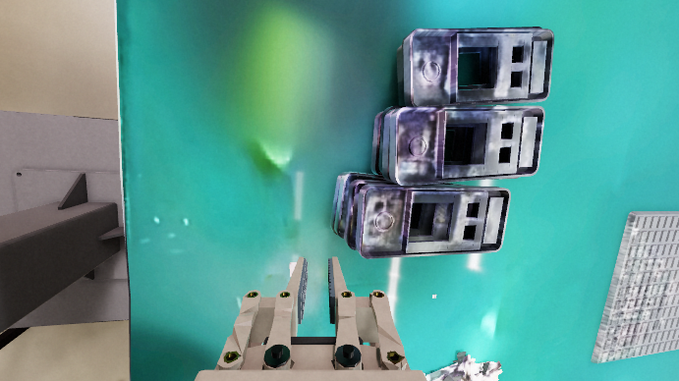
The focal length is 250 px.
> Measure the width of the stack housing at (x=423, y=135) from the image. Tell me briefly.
It's about 6 centimeters across.
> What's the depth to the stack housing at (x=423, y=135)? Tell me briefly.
Roughly 19 centimeters from the viewpoint.
